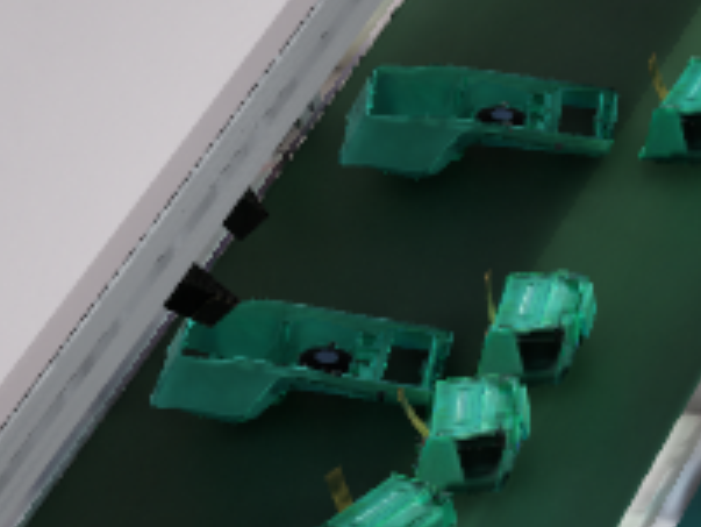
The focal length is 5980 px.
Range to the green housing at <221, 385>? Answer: 12.6 ft.
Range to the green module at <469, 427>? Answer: 12.2 ft.
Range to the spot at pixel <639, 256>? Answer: 13.0 ft.
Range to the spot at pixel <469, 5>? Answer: 14.3 ft.
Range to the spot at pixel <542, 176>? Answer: 13.4 ft.
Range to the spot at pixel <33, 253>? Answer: 9.9 ft.
